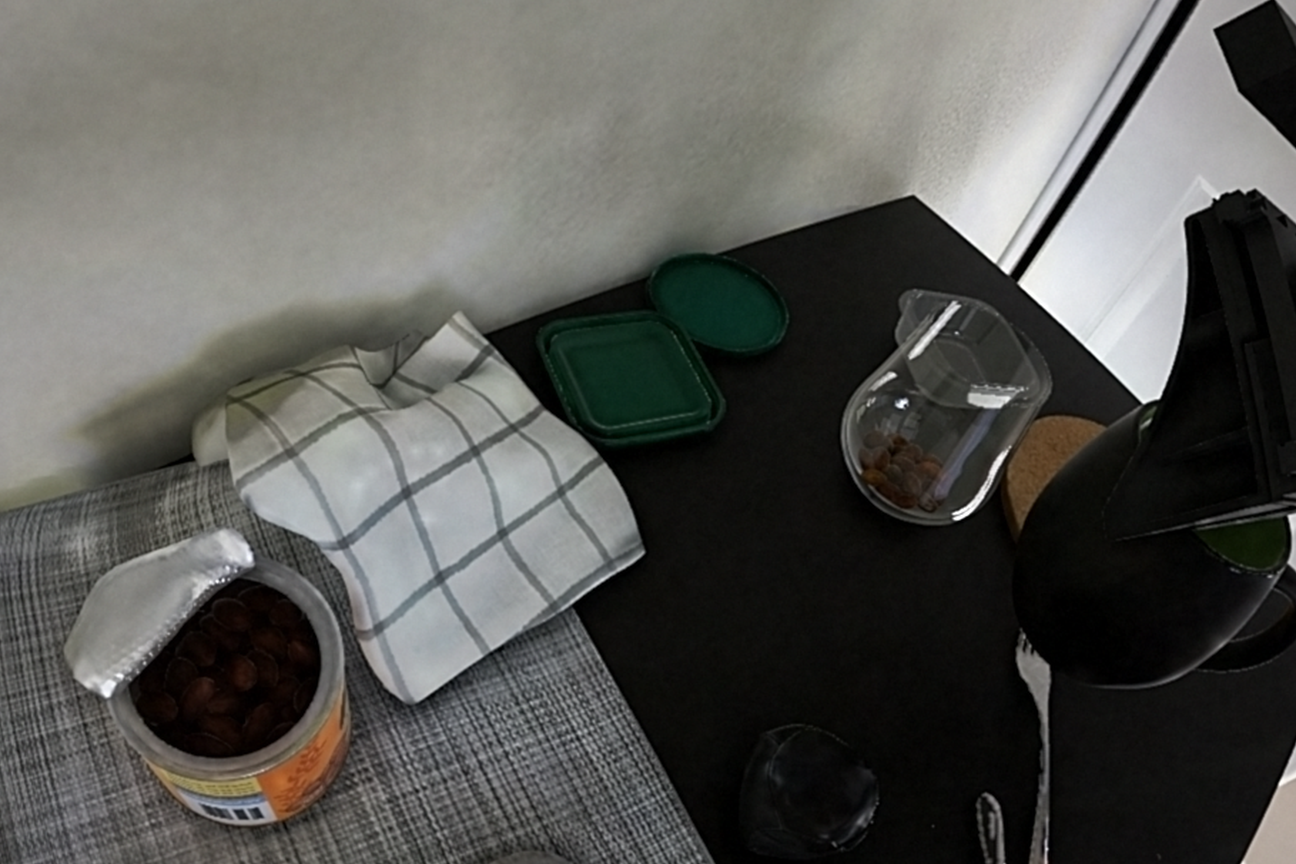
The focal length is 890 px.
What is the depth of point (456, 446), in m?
0.35
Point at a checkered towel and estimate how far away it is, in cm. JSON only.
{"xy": [411, 422], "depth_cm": 33.6}
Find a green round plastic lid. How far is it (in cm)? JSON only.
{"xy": [737, 300], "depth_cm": 53.8}
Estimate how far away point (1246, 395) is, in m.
0.23
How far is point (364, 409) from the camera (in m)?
0.33
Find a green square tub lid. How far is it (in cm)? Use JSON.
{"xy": [669, 392], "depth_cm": 47.5}
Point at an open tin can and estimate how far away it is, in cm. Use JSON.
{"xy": [178, 575], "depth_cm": 27.7}
